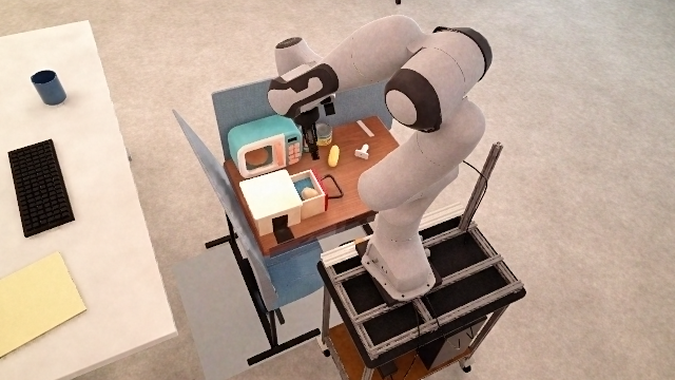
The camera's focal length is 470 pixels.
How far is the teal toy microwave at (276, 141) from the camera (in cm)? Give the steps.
Physical span ≈ 23.7 cm
Edges: (231, 155), (301, 134)
Span in pixels = √((301 − 231)² + (155 − 134)²) = 73 px
Depth = focal length × physical span / span in pixels = 470 × 23.7 / 73 = 152.6 cm
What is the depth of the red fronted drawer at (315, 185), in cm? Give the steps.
Physical span ≈ 13.8 cm
Edges: (310, 170), (324, 212)
Span in pixels = √((324 − 310)² + (212 − 170)²) = 44 px
Depth = focal length × physical span / span in pixels = 470 × 13.8 / 44 = 147.4 cm
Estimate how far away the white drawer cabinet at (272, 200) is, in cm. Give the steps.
Physical span ≈ 20.9 cm
Edges: (263, 175), (288, 239)
Span in pixels = √((288 − 263)² + (239 − 175)²) = 69 px
Depth = focal length × physical span / span in pixels = 470 × 20.9 / 69 = 142.4 cm
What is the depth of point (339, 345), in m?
1.72
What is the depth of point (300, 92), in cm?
100.3
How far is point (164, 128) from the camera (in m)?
2.62
